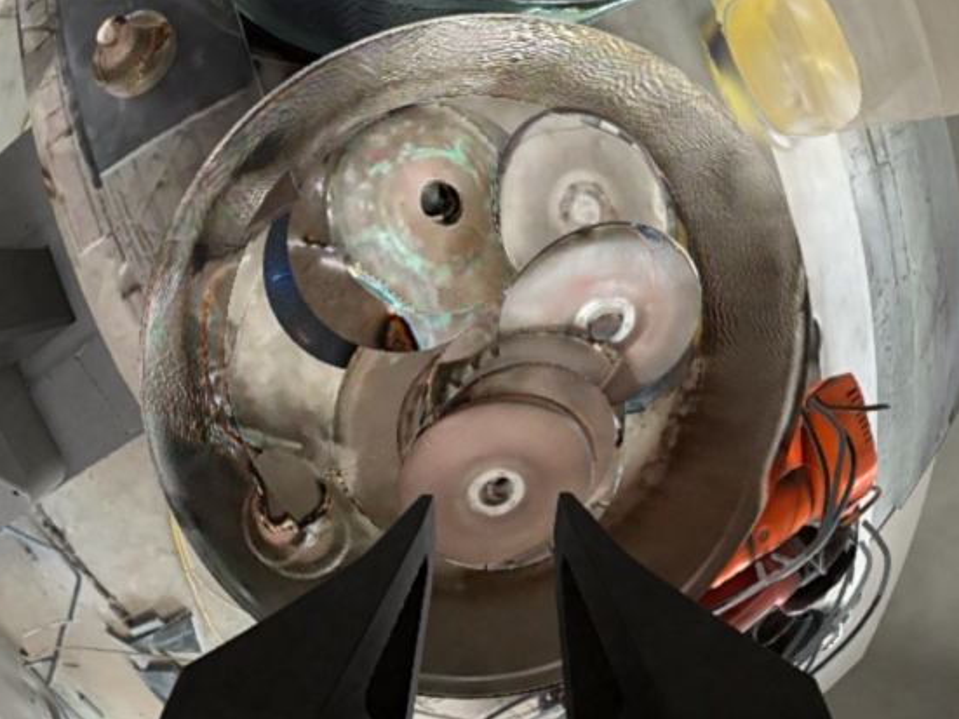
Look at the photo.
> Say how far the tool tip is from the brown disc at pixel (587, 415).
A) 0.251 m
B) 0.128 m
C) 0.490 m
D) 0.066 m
B)
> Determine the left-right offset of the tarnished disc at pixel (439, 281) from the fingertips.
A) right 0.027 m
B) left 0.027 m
B)
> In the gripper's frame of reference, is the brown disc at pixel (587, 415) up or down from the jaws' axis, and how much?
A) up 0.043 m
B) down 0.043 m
B)
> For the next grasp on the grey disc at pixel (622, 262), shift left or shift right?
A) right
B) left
A)
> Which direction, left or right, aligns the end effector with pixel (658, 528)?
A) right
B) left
A)
